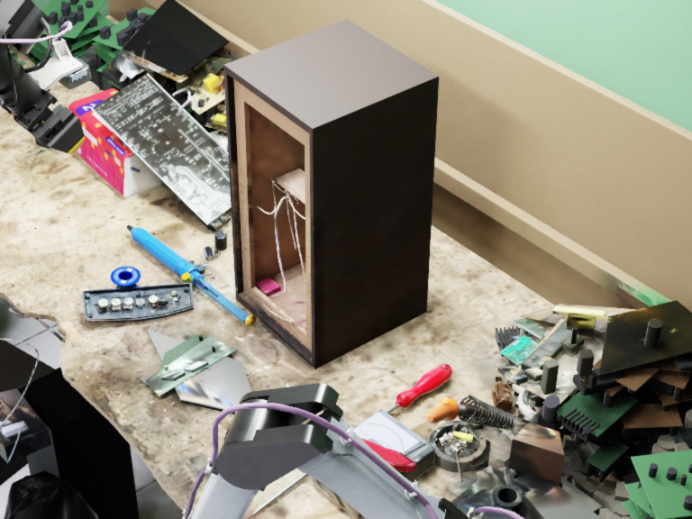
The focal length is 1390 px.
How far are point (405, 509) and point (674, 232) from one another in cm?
70.1

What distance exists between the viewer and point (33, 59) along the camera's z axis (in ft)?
9.44

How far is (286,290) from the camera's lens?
220.0 cm

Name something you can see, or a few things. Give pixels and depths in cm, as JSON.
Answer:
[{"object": "dark board", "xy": [645, 337], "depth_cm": 195.3}, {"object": "large black circuit board", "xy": [133, 114], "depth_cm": 246.9}, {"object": "flat black panel", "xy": [180, 42], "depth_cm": 260.8}, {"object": "flat grey panel", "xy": [212, 386], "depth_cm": 210.5}, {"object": "brown block", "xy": [546, 443], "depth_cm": 187.6}, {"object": "open wooden speaker box", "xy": [339, 255], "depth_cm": 203.9}]

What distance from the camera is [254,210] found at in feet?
7.16

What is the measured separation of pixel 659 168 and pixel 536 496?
49.2 centimetres

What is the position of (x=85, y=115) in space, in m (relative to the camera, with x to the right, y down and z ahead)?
(-0.475, -0.262, 2.533)

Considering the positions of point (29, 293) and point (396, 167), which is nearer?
point (396, 167)

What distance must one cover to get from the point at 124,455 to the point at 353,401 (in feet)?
2.74

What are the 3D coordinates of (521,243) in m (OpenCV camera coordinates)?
(0.286, -0.026, 2.268)

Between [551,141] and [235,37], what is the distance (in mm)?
800

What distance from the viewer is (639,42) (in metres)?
1.92

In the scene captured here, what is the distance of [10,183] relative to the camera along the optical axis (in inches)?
99.69

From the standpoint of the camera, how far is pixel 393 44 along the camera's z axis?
7.575 ft

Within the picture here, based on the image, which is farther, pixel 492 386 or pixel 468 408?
pixel 492 386

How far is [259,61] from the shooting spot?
200.8 cm

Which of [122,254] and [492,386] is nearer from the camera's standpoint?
[492,386]

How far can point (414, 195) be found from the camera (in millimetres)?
2079
